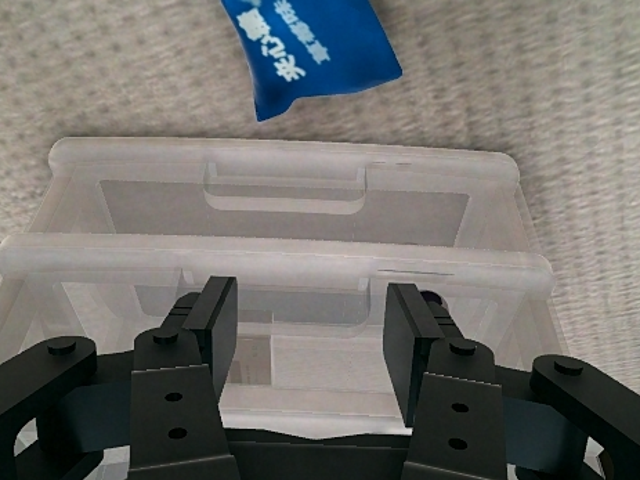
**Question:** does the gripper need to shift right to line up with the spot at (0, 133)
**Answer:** no

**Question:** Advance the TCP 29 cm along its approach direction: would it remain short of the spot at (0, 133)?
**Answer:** no

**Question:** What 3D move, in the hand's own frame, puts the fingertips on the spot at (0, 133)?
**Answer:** left: 14.2 cm, up: 3.9 cm, forward: 12.1 cm

